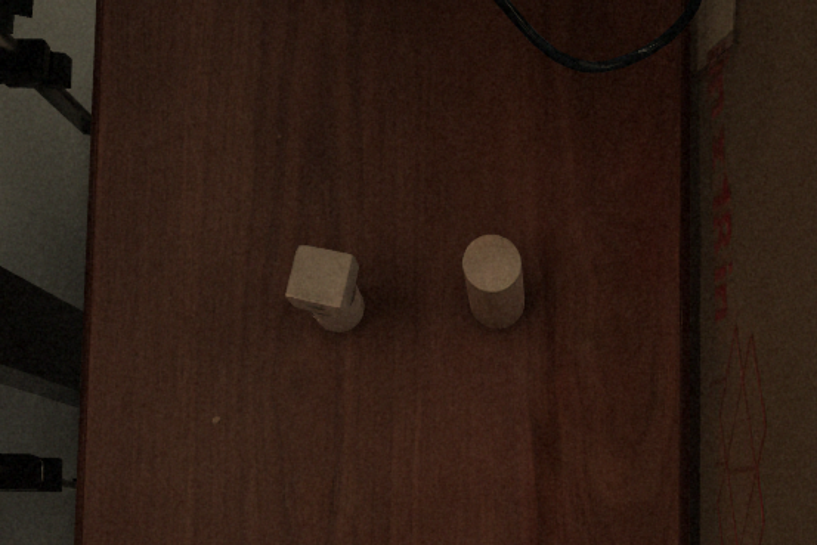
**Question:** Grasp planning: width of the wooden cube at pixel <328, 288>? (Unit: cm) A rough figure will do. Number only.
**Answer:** 4

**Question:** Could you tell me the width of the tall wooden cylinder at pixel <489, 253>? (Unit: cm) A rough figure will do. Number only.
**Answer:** 3

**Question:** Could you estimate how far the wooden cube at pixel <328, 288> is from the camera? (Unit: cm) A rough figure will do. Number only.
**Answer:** 69

